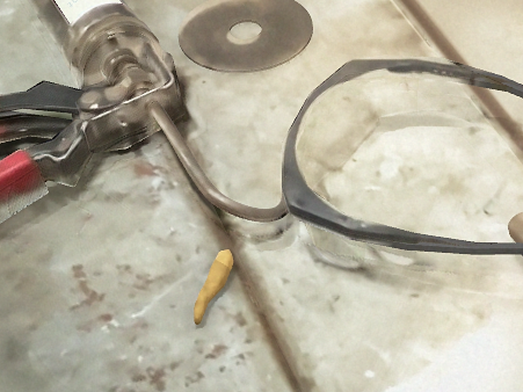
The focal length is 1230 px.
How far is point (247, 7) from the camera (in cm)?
85.7
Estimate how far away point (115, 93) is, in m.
0.737
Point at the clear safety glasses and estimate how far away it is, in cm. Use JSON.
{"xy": [310, 138], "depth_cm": 71.2}
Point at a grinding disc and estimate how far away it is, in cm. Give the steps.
Location: (210, 46)
Endpoints: (177, 36), (311, 36)
Size in pixels = 311 - 177 = 134 px
Actual size: about 9.1 cm
Distance from the camera = focal length * actual size / size in pixels = 1230 * 9.1 / 134 = 83.5 cm
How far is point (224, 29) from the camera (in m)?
0.839
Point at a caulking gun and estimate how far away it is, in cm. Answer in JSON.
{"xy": [108, 70], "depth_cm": 75.6}
